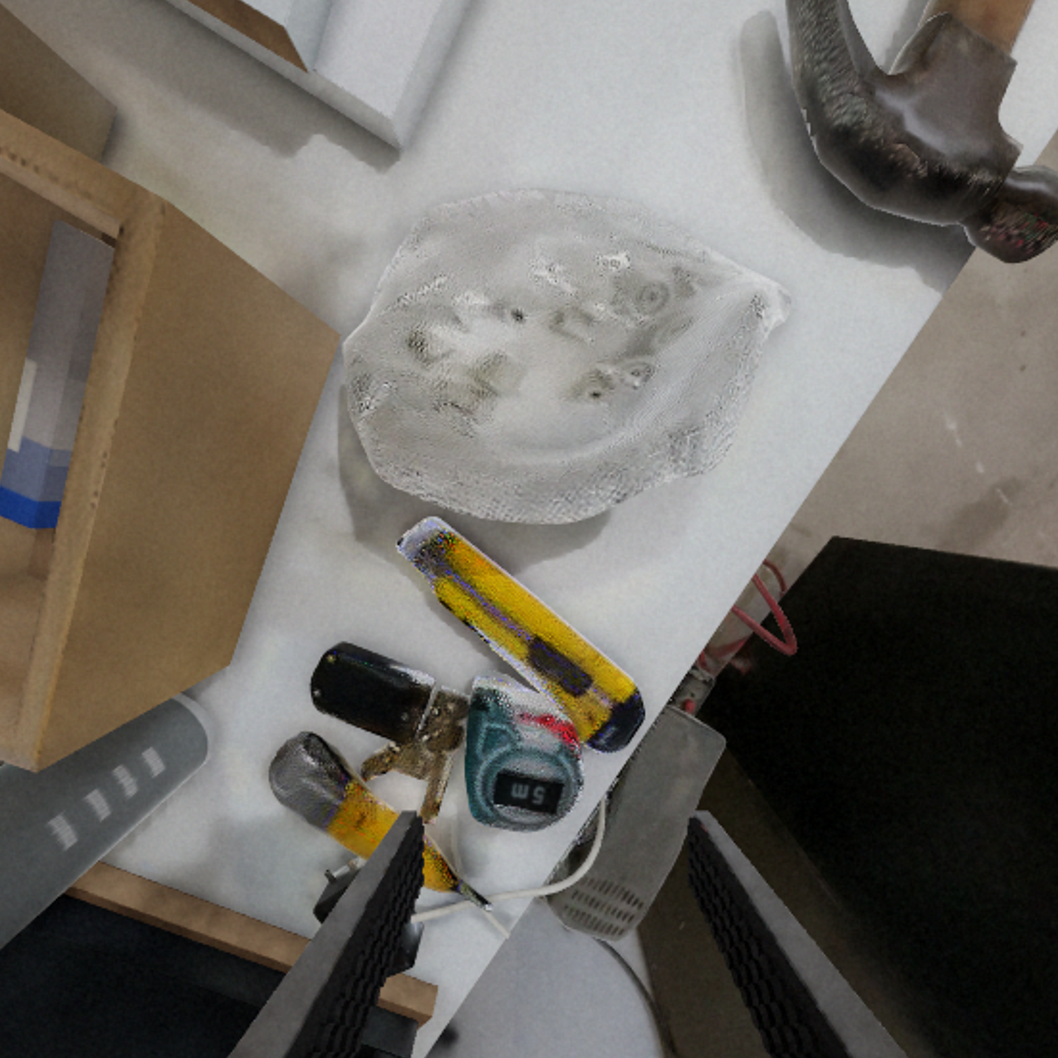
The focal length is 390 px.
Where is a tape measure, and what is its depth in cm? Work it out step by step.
Position in the image: (525, 782)
Edge pixels: (524, 687), (524, 833)
Size in the image = 833 - 687 = 146 px
Physical size ≈ 6.9 cm
Depth = focal length · physical size / size in the image = 390 · 6.9 / 146 = 18.4 cm
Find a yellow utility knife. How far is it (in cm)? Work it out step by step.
Position in the image: (484, 586)
Edge pixels: (418, 523), (632, 737)
Size in the image = √((632 - 418)² + (737 - 523)²) = 303 px
Physical size ≈ 14.5 cm
Depth = focal length · physical size / size in the image = 390 · 14.5 / 303 = 18.7 cm
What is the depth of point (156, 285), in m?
0.095
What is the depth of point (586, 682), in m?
0.189
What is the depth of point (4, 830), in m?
0.131
